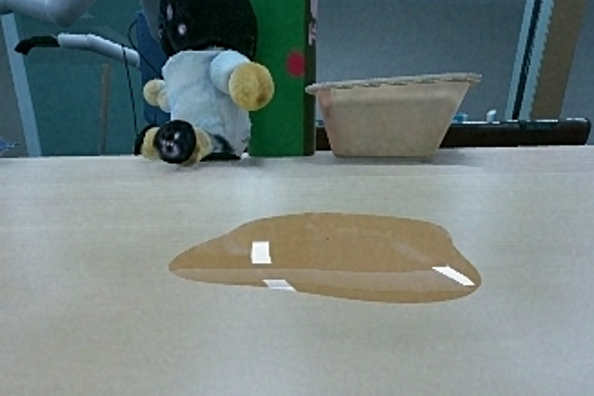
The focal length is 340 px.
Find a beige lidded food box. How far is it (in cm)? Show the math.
Pixel: (358, 117)
Opposite edges: (393, 83), (397, 157)
Span in pixels = √((397 − 393)² + (157 − 83)²) = 74 px
True span ≈ 5.4 cm
Depth = focal length × true span / span in pixels = 340 × 5.4 / 74 = 24.8 cm
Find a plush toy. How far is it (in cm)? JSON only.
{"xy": [227, 75], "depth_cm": 23.3}
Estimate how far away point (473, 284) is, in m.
0.050
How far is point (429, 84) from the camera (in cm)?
23.3
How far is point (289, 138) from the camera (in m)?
0.315
